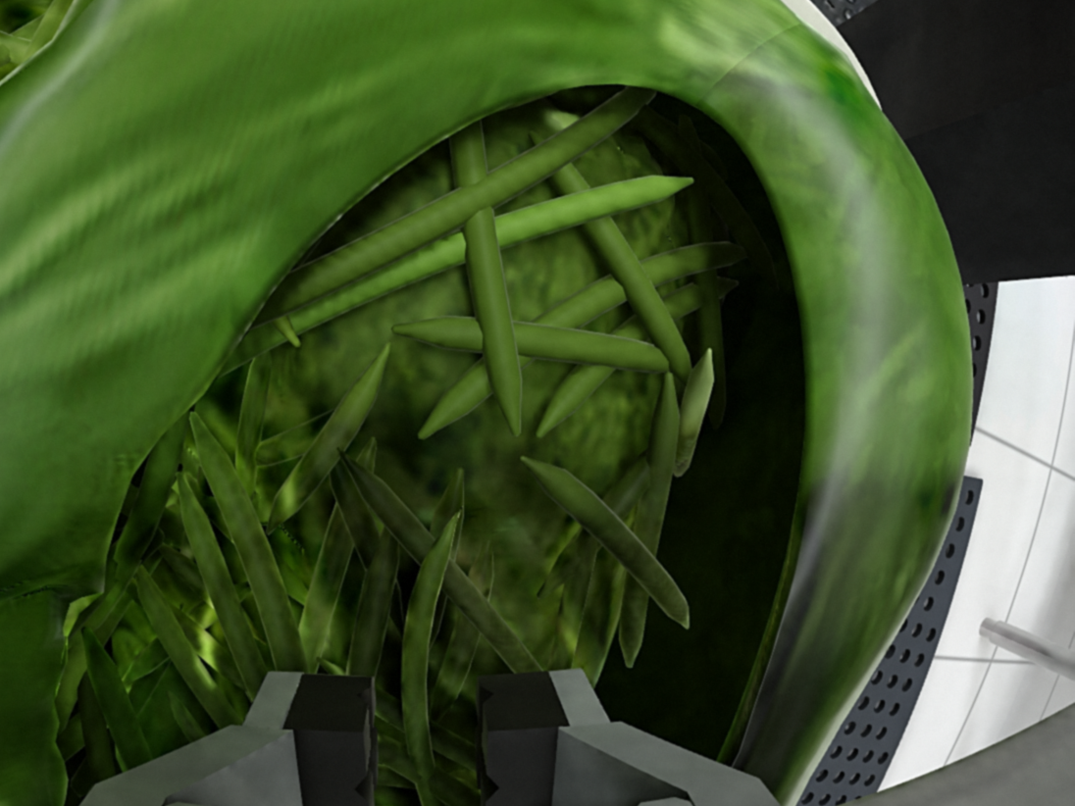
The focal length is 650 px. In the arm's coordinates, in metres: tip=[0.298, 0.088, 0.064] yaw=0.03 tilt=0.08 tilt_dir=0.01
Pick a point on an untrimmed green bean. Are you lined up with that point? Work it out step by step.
Untrimmed green bean: pixel (423, 630)
Spot straight below the gripper: (421, 688)
Offset right in the picture ≈ -0.001 m
Offset up in the picture ≈ 0.011 m
Picture right, in the arm's axes = (cos(yaw), sin(yaw)) = (cos(0.03), sin(0.03)) = (1.000, 0.030)
Picture up, in the arm's axes = (-sin(yaw), cos(yaw)) = (-0.030, 1.000)
Move = offset right × picture right + offset up × picture up = -0.001 × (1.000, 0.030) + 0.011 × (-0.030, 1.000) = (-0.001, 0.011) m
Target = tip + move = (0.298, 0.088) + (-0.001, 0.011) = (0.297, 0.099) m
Distance to move = √((-0.001)² + 0.011²) = 0.011 m
Lined up (within 0.02 m)? 0.011 < 0.02, so yes
